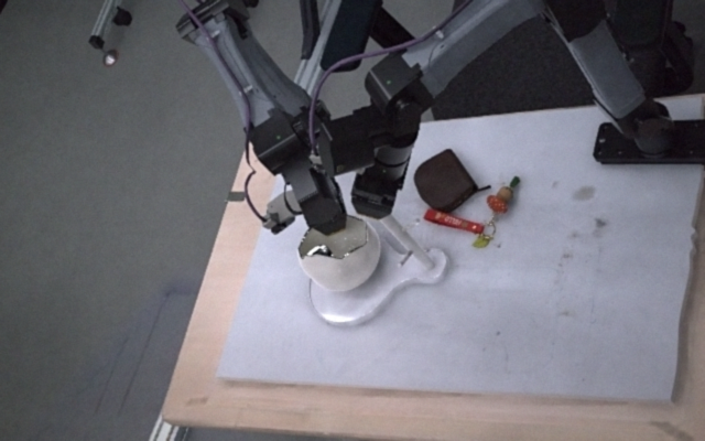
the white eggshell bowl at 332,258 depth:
5.6 ft
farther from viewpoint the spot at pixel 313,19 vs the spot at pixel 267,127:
The spot at pixel 313,19
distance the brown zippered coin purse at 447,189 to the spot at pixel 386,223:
0.7 ft
